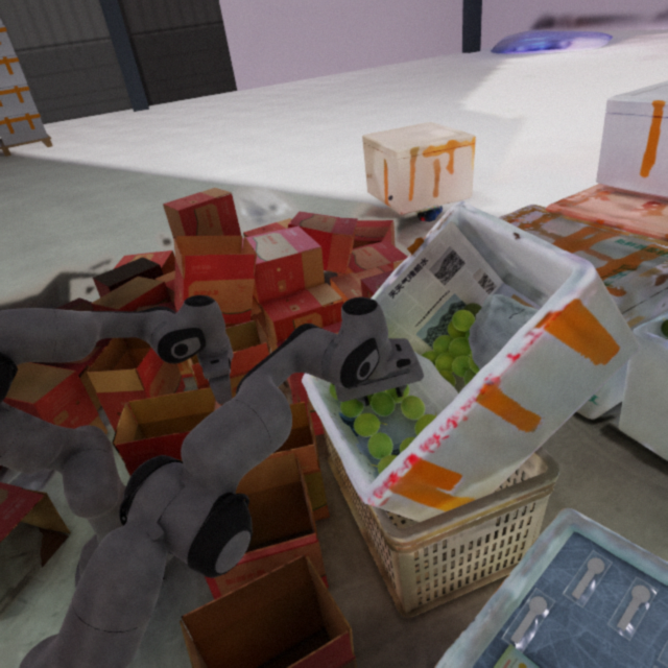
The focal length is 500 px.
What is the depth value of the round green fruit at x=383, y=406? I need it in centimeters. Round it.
116
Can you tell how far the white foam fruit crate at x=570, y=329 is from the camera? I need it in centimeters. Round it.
90
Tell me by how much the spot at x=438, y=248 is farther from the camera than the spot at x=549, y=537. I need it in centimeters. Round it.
28
